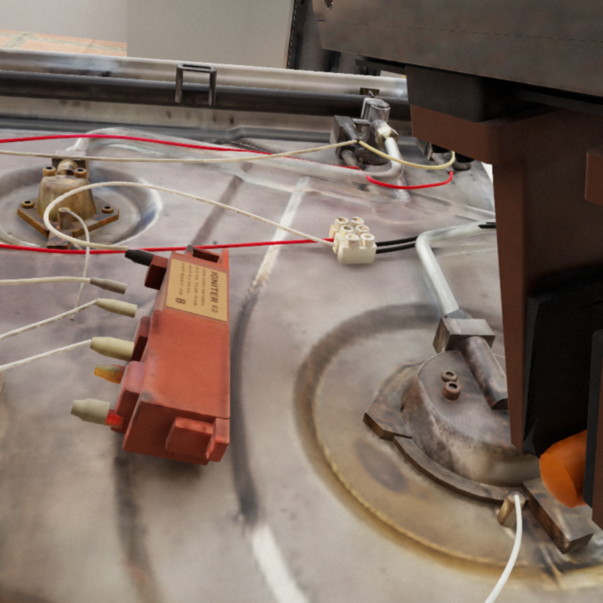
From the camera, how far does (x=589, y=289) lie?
113mm

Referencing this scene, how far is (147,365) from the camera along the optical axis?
194 mm

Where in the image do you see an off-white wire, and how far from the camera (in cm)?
(28, 360), 19.3 cm

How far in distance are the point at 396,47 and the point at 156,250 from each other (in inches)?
7.97

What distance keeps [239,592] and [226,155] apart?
0.26 meters

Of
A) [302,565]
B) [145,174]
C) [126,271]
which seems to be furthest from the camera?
[145,174]

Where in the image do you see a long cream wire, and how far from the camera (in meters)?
(111,158), 0.329 meters

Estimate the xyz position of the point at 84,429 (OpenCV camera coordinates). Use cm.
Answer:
(-6.9, 4.1, 20.8)

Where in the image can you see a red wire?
[211, 247]

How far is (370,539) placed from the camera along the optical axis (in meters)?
0.19

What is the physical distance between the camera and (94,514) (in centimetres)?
18.3

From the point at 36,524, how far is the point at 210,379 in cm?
6.2

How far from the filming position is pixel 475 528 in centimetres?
20.2

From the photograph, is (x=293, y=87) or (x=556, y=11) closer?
(x=556, y=11)

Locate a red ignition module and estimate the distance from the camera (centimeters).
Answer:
(179, 395), 18.9 centimeters

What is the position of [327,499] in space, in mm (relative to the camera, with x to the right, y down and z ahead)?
(8, 60, 196)

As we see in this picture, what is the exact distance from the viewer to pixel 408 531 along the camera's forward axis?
0.650 ft

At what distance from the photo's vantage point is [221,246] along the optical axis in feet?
1.00

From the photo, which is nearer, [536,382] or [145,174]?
[536,382]

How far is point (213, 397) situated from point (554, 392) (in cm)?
10.4

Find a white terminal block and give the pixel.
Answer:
[357,246]

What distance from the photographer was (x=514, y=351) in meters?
0.12
